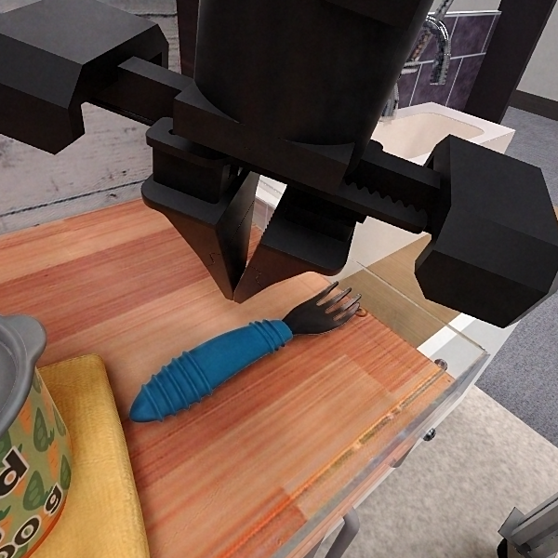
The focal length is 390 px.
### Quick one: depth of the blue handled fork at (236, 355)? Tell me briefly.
The depth is 17.8 centimeters.

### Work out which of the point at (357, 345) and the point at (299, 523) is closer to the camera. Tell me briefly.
Looks like the point at (299, 523).

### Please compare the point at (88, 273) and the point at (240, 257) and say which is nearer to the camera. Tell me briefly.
Going with the point at (240, 257).

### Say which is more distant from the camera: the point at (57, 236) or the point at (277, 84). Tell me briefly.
The point at (57, 236) is further.

